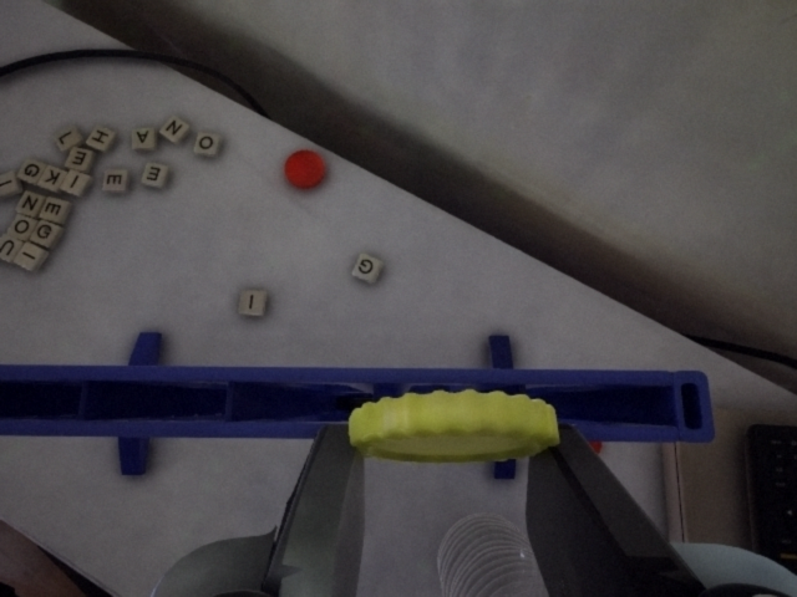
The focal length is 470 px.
Up or down, and how much, to bring the fingers in line with the red disc at x=301, y=174 in the wrist camera picture? Target offset 2.6 inches up.
Distance the end effector must still advance to draw even with the red disc at x=301, y=174? It's 12.6 inches.
How far to the side of the end effector does the red disc at x=301, y=174 lie? 3.4 inches to the left.
